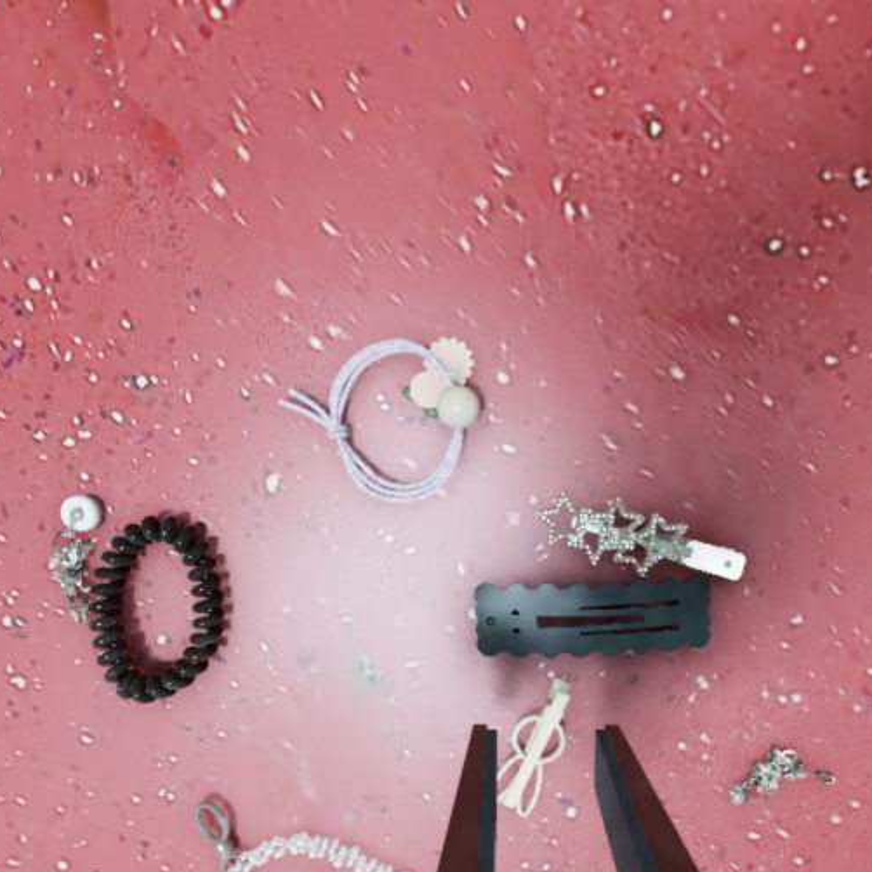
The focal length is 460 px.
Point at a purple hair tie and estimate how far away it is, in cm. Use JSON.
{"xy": [443, 374], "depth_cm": 15.1}
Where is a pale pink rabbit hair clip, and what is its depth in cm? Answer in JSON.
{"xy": [539, 733], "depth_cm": 16.5}
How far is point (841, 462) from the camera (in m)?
0.162
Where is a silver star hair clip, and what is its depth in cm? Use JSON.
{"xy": [620, 539], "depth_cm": 16.0}
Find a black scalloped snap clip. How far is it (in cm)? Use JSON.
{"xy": [693, 634], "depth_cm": 16.6}
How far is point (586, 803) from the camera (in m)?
0.176
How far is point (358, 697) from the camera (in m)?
0.173
